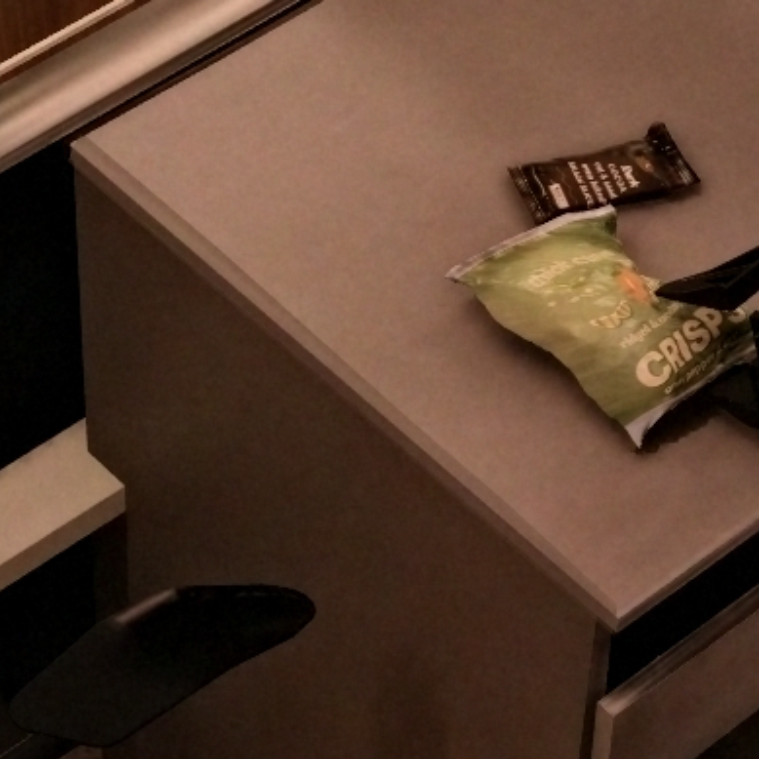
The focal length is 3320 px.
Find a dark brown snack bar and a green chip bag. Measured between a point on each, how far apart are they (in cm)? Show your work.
Dark brown snack bar: at (639, 180), depth ≈ 258.4 cm
Green chip bag: at (559, 301), depth ≈ 244.1 cm
Offset in the image plane ≈ 12.1 cm
Depth offset = 258.4 - 244.1 = 14.3 cm
Straight-line distance = √(offset in the image plane² + depth offset²) = √(12.1² + 14.3²) = 18.7 cm
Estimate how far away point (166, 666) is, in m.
2.385
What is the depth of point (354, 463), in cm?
251.0
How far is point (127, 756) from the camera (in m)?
3.155
